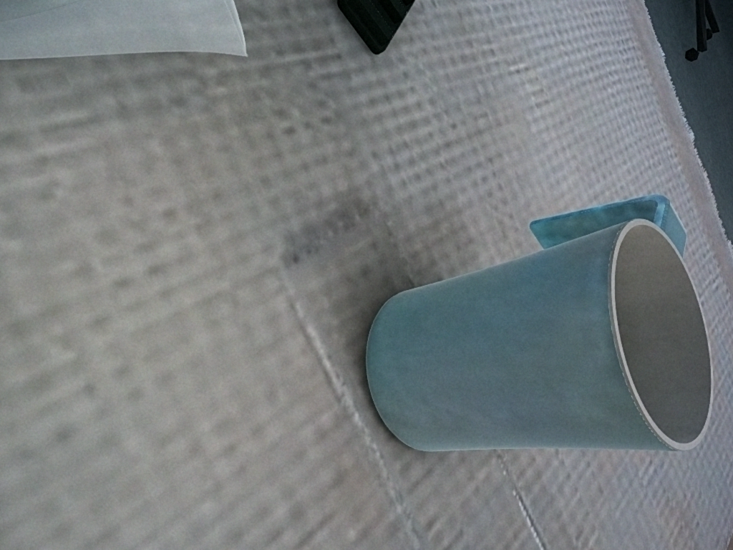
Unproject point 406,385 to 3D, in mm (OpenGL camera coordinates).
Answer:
(15, -41, -259)

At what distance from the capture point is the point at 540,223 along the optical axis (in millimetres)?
310

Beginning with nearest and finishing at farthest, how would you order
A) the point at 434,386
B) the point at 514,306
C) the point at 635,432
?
the point at 635,432 → the point at 514,306 → the point at 434,386

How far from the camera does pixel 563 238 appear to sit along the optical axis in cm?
30.8

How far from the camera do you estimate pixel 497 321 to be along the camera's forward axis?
0.762 feet

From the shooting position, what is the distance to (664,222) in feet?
0.842

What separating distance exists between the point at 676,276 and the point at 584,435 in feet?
0.241

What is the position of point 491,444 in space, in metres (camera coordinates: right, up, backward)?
(0.046, -0.062, -0.255)

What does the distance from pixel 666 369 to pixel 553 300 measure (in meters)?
0.071

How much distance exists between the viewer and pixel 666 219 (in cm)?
25.8

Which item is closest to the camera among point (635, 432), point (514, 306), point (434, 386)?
point (635, 432)

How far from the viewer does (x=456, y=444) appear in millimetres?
264

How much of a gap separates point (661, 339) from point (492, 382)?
0.248 ft

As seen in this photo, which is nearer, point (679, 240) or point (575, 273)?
point (575, 273)

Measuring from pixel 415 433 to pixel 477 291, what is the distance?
0.063 meters

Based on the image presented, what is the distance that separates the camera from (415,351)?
0.841 feet

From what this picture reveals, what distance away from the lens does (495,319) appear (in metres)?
0.233

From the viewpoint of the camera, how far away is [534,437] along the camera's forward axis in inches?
9.32

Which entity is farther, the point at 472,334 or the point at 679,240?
the point at 679,240

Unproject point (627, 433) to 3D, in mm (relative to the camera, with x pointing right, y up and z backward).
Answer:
(79, -48, -211)

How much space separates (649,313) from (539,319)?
0.069 meters

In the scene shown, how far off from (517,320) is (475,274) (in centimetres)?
3.9

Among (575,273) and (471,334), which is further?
(471,334)
